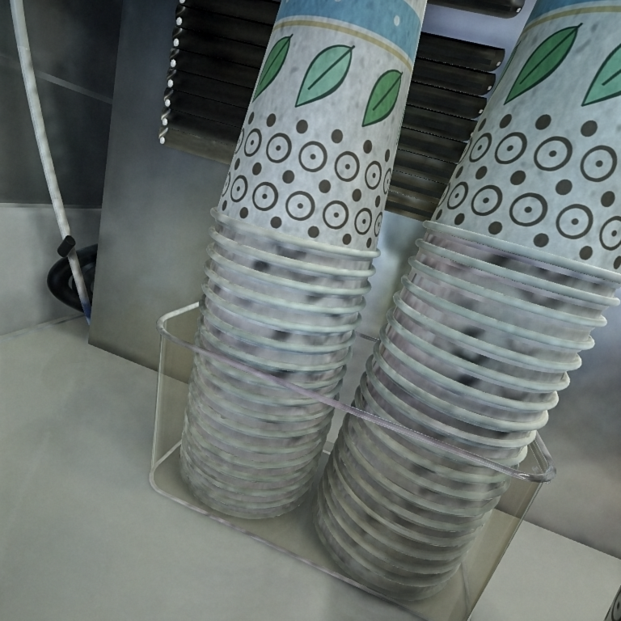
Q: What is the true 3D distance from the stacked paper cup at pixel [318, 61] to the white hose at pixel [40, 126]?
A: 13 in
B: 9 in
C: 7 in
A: B: 9 in
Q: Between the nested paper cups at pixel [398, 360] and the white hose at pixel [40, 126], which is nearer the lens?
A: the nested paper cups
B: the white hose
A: A: the nested paper cups
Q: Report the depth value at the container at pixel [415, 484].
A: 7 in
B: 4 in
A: A: 7 in
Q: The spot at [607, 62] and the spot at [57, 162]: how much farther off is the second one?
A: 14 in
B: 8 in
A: B: 8 in
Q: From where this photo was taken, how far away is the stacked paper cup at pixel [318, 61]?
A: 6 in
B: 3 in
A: A: 6 in
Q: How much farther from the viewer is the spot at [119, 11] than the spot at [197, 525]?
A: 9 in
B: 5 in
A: B: 5 in
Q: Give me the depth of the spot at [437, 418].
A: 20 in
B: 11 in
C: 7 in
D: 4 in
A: C: 7 in
